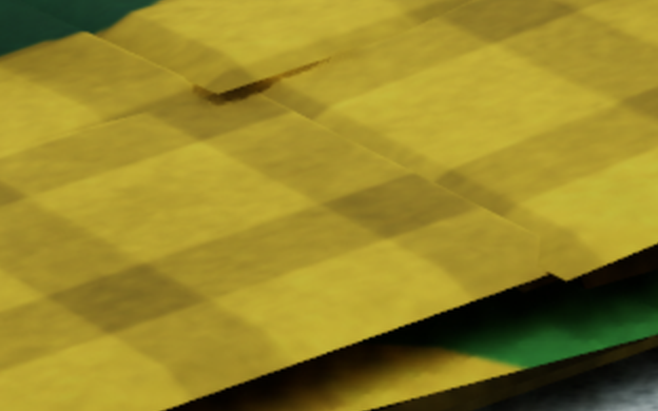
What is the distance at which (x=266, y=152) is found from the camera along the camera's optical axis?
638 mm

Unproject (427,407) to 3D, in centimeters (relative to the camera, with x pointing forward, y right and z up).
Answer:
(60.3, 1.2, -2.4)

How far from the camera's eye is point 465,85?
25.54 inches

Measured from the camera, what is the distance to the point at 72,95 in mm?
657

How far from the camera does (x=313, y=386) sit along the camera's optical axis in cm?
59.5

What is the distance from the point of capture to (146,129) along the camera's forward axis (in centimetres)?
64.7

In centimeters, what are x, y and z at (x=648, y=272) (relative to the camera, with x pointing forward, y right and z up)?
(62.2, 3.9, -0.8)

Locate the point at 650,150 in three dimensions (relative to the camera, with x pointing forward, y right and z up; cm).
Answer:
(62.5, 3.9, 0.7)

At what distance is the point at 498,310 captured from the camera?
2.009ft

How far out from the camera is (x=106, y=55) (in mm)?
669

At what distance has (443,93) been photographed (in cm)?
64.7

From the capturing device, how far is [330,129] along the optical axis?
643mm
